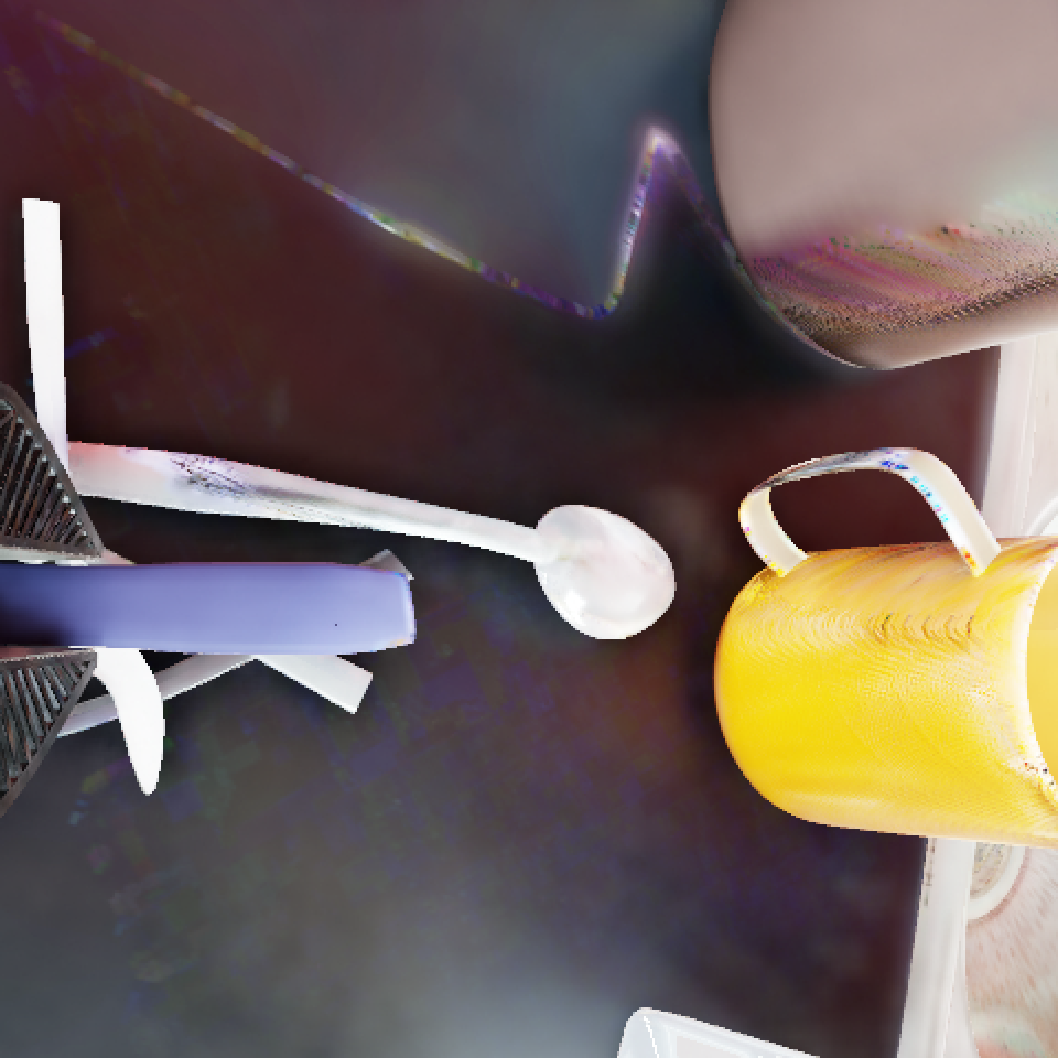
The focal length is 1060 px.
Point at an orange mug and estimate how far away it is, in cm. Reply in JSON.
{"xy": [968, 631], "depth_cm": 25.3}
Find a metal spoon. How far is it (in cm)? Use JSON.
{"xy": [600, 580], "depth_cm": 29.3}
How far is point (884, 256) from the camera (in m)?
0.308
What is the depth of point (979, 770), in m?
0.252
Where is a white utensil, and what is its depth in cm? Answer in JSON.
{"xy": [45, 369], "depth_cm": 24.5}
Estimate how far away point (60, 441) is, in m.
0.245
